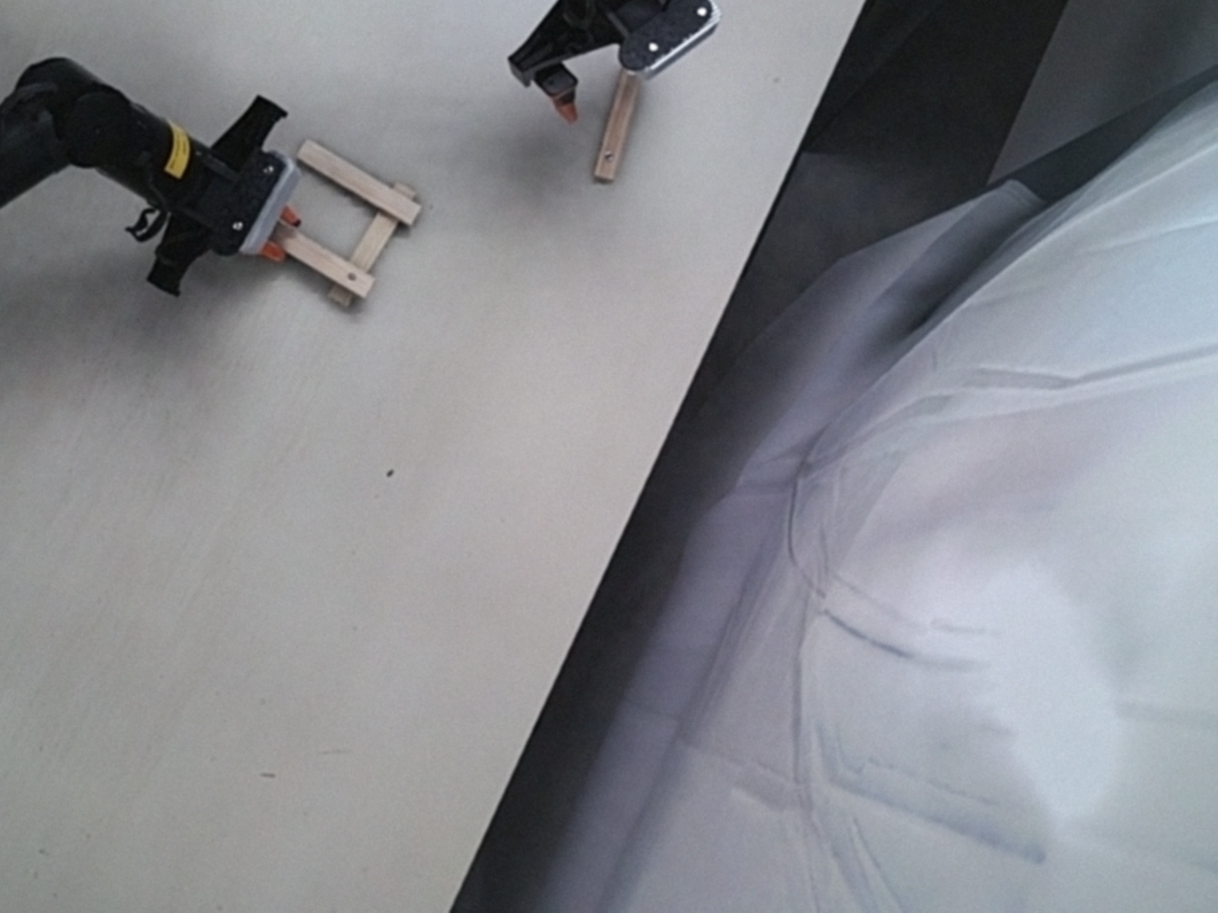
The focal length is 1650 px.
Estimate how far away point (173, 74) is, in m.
1.334
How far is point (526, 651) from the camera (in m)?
1.356
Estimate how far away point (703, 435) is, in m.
1.998
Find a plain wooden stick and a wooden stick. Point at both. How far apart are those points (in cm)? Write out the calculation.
Plain wooden stick: pixel (404, 212), depth ≈ 133.8 cm
Wooden stick: pixel (359, 279), depth ≈ 131.9 cm
Gap in the image plane ≈ 6.6 cm
Depth gap = 133.8 - 131.9 = 1.9 cm
Distance = sqrt(gap in the image plane^2 + depth gap^2) = sqrt(6.6^2 + 1.9^2) = 6.9 cm
